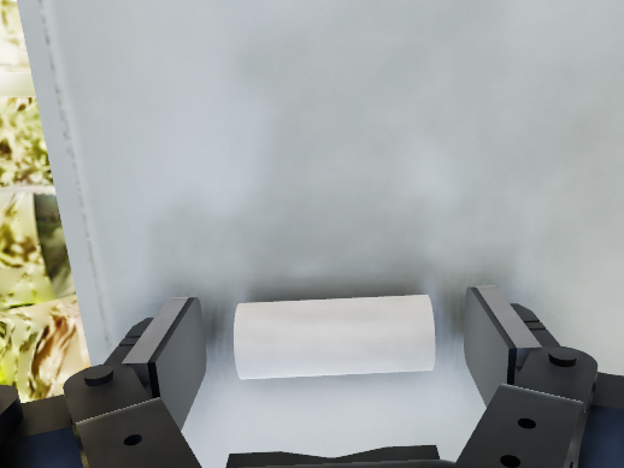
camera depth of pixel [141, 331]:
5 inches
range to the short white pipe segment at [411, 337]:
5 inches
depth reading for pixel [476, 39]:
5 inches
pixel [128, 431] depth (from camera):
3 inches
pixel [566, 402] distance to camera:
3 inches
